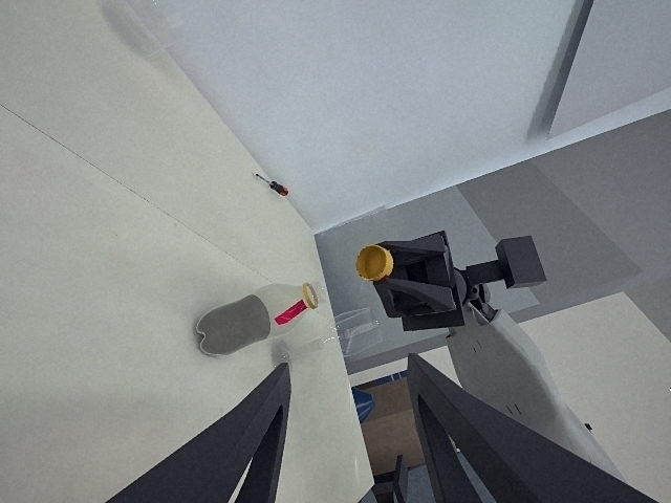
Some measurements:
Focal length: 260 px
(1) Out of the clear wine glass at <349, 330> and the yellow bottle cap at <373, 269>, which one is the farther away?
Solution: The clear wine glass
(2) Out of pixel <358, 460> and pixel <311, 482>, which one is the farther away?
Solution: Pixel <358, 460>
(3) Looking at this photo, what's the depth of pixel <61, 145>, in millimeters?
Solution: Approx. 243 mm
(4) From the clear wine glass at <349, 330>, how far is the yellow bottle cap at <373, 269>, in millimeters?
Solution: Approx. 207 mm
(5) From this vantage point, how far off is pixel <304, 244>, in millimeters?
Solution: Approx. 876 mm
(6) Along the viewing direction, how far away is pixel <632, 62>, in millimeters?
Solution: Approx. 757 mm
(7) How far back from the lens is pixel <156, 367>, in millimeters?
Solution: Approx. 245 mm
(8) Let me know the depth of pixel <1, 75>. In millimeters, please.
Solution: Approx. 219 mm
